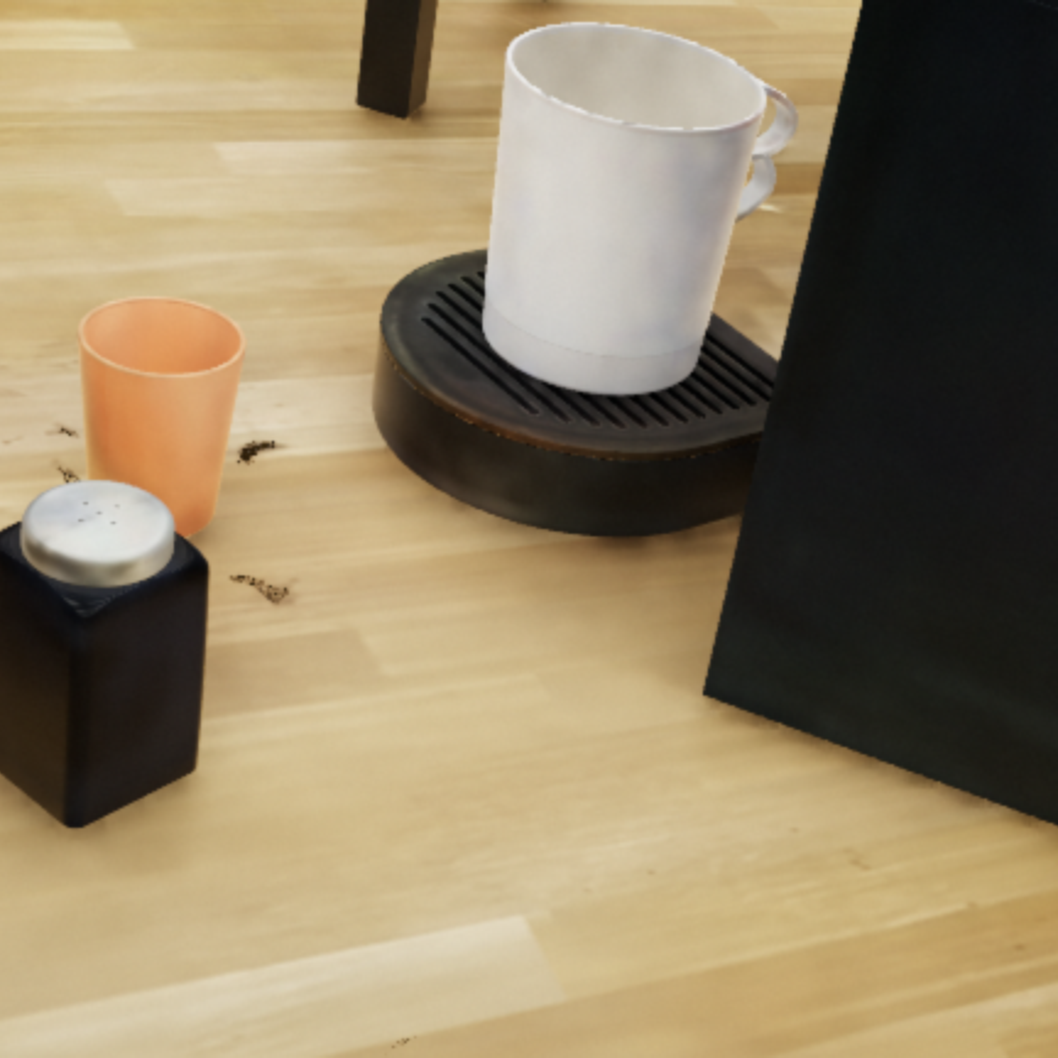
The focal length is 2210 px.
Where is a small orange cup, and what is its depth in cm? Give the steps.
Location: (189, 385)
Endpoints: (81, 399), (229, 427)
Size in the image = sqrt((229 - 81)^2 + (427 - 399)^2) = 151 px
True size ≈ 3.7 cm
Depth = focal length * true size / size in the image = 2210 * 3.7 / 151 = 54.2 cm
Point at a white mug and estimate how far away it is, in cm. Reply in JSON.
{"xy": [630, 167], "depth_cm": 57.9}
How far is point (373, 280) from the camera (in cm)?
71.6
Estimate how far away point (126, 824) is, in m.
0.484
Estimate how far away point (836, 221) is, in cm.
48.7
